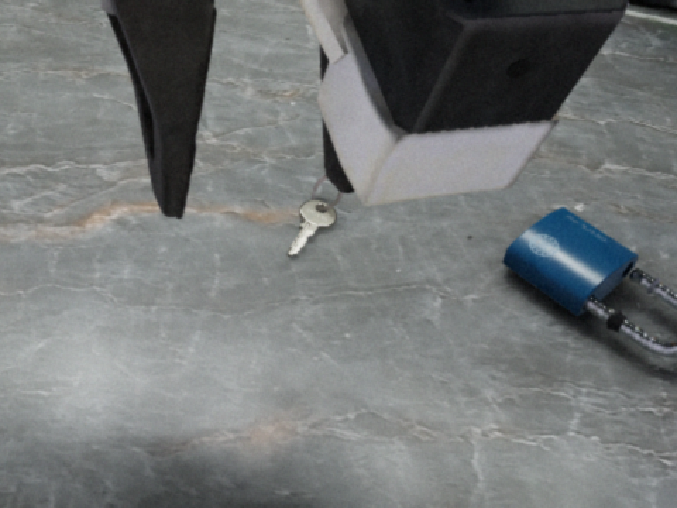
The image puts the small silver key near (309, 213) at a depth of 0.341 m.
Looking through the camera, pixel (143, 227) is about 0.328 m away.
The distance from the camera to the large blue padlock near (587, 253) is 0.326 m.
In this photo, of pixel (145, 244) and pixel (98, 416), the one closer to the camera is pixel (98, 416).
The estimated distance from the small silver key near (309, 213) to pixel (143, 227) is 0.063 m.
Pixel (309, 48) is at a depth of 0.439 m.
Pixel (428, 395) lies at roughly 0.287 m from the camera.
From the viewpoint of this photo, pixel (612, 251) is 0.329 m away.
